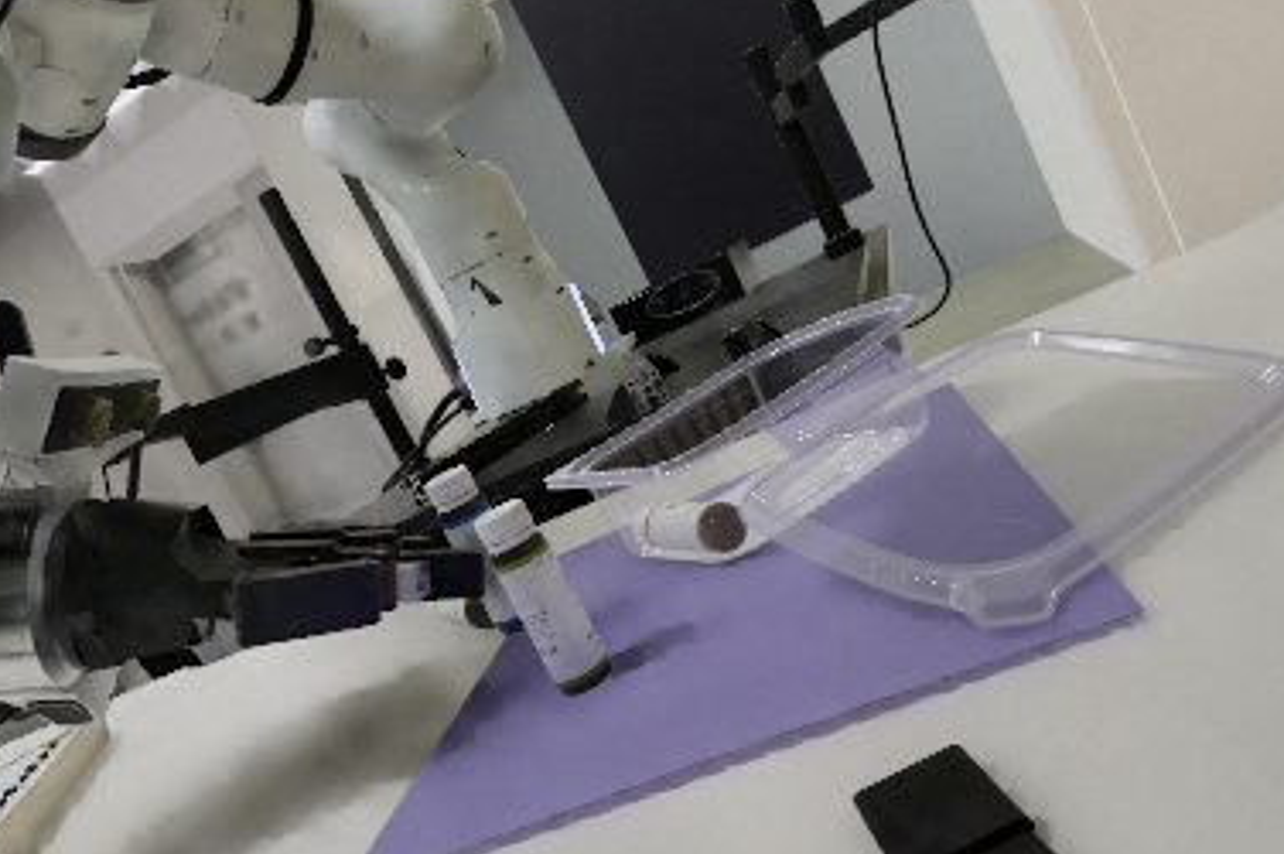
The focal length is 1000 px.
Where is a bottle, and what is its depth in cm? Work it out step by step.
Location: (589, 667)
Opposite edges: (515, 544), (592, 689)
Apparent span = √((592 − 515)² + (689 − 544)²) = 164 px
True span ≈ 6.5 cm
Depth = focal length × true span / apparent span = 1000 × 6.5 / 164 = 39.6 cm
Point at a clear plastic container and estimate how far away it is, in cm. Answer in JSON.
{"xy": [845, 415], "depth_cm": 42.8}
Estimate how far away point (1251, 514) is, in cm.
28.2
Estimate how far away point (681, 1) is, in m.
2.082
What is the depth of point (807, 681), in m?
0.312
